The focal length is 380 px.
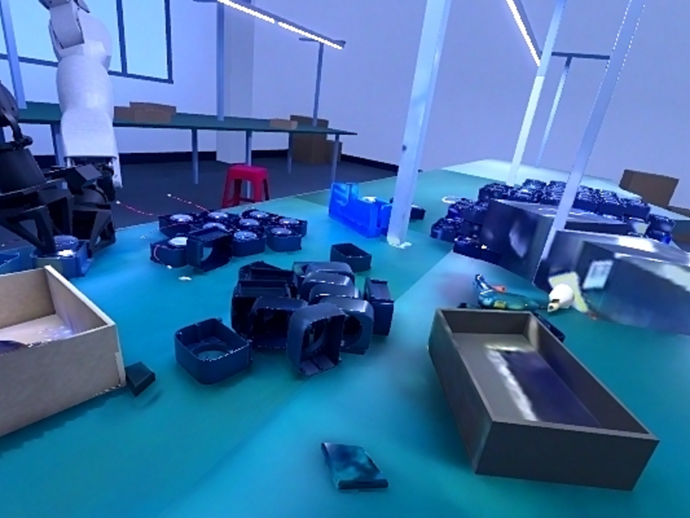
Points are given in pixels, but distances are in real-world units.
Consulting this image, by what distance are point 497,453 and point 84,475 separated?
1.179 ft

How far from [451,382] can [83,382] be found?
1.280 ft

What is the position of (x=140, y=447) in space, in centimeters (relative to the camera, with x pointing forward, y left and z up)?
(35.6, 18.4, -17.1)

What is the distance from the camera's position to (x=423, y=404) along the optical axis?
0.444 metres

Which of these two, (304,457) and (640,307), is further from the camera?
(640,307)

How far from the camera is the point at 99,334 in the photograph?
389mm

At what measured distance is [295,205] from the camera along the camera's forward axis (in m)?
1.227

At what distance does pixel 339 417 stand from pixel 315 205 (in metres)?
0.920

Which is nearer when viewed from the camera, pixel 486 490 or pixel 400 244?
pixel 486 490

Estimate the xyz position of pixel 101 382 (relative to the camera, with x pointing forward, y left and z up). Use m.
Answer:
(0.405, 0.249, -0.127)

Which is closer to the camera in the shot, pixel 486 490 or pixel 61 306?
pixel 486 490

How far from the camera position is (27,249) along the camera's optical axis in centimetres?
70.5

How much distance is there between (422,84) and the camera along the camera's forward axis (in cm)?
83.1

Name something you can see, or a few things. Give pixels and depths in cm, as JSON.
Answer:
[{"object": "dark housing", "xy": [193, 336], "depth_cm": 48.7}, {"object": "black housing", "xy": [220, 254], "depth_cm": 75.7}]

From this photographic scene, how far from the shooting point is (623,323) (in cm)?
70.4

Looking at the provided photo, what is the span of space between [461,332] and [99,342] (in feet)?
1.453

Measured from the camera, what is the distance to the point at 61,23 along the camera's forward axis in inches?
35.92

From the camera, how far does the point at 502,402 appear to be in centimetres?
41.8
